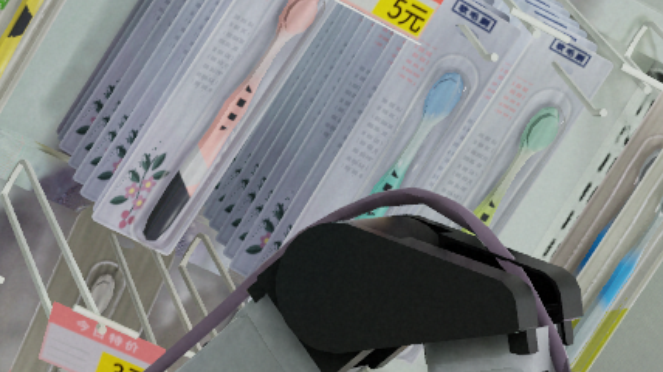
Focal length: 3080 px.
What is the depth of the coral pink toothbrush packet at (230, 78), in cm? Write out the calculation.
True span ≈ 5.5 cm
Edges: (196, 56), (269, 104)
Apparent span = √((269 - 196)² + (104 - 56)²) = 87 px
Depth = focal length × true span / apparent span = 3080 × 5.5 / 87 = 194.7 cm
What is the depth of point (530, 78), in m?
1.886
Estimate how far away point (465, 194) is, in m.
1.910
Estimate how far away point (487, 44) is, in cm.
182.6
